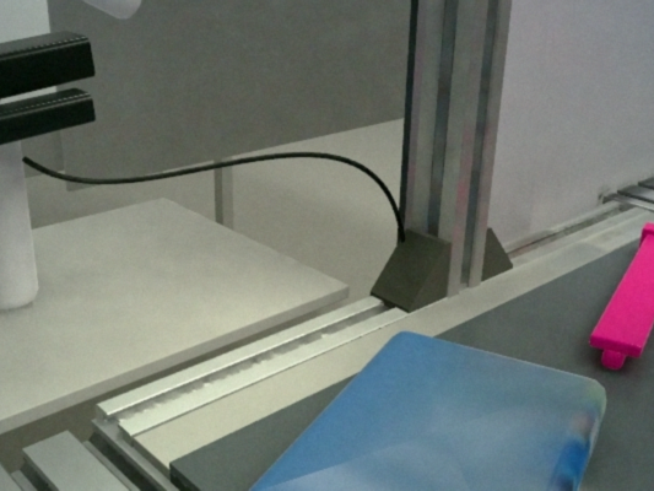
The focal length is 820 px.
[INFO] camera range to the pink bar located at <632, 297>: 410 mm
[INFO] the surface at <393, 57> camera distance: 1045 mm
[INFO] measured depth of the surface at <423, 122>: 426 mm
[INFO] lens-to-surface at <269, 157> distance: 412 mm
[INFO] the surface at <393, 57> distance from the pink bar located at <632, 297>: 692 mm
[INFO] distance between the surface at <269, 157> and the surface at <423, 122>: 83 mm
[INFO] distance camera to the surface at <165, 479>: 308 mm
